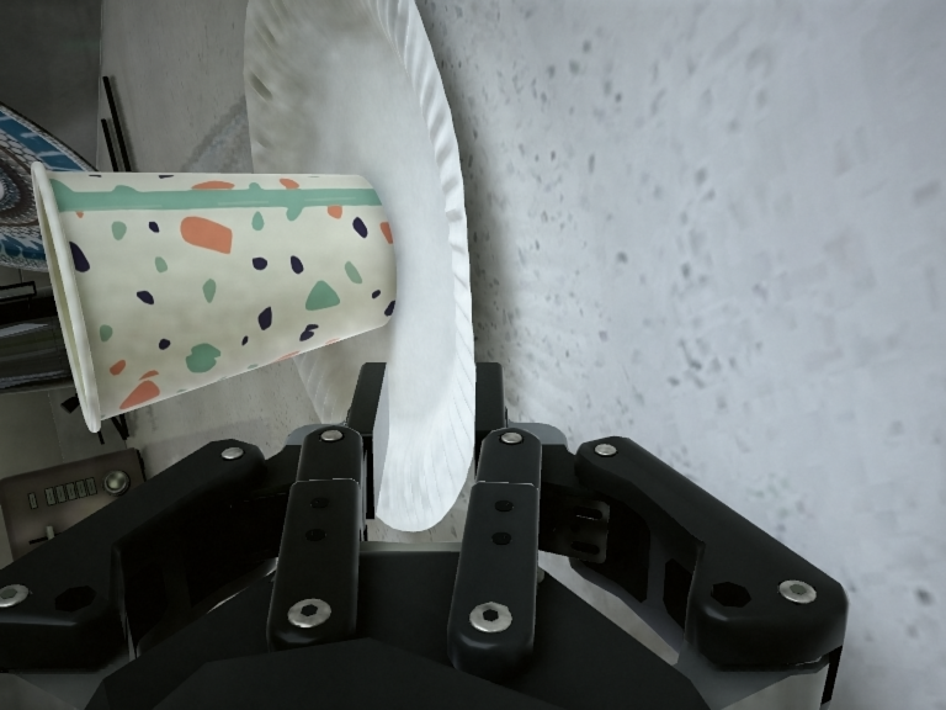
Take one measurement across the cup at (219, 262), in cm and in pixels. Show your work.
Actual size ≈ 13.1 cm
Endpoints: (54, 299), (389, 225)
Size in pixels = sqrt((389 - 54)^2 + (299 - 225)^2) = 343 px
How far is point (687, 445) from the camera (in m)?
0.197
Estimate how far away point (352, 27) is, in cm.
30.9
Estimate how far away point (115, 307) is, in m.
0.268
